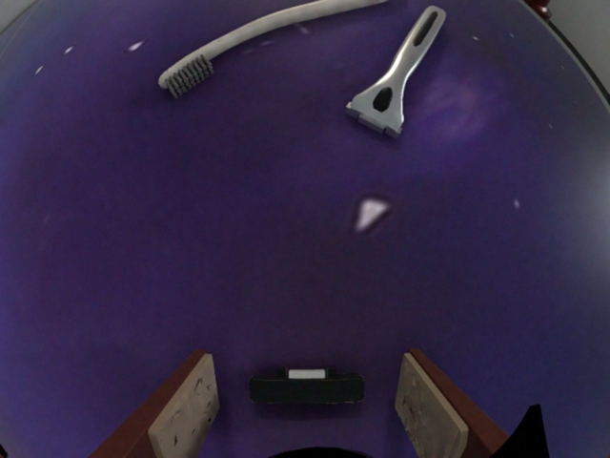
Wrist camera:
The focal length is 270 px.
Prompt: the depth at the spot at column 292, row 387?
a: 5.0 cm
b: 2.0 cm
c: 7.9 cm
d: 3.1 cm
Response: c

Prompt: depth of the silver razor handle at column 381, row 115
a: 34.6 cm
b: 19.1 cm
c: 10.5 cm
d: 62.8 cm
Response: c

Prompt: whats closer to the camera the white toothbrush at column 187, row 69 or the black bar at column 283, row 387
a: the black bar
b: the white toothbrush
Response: a

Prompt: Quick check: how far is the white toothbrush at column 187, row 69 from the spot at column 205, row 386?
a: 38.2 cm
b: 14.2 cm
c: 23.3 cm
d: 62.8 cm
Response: b

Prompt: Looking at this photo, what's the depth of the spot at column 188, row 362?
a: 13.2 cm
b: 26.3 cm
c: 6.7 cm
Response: c

